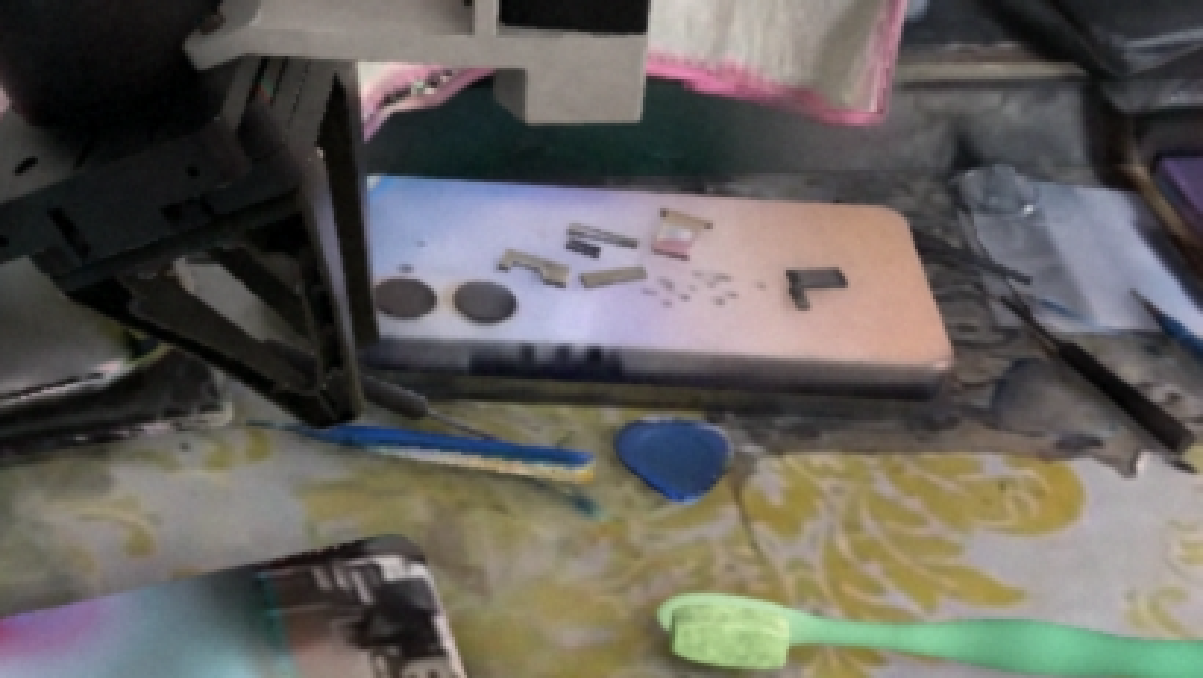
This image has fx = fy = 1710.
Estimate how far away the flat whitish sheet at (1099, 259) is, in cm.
53.3
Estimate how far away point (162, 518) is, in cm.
41.6
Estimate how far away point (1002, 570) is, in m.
0.426
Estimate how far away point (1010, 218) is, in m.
0.535
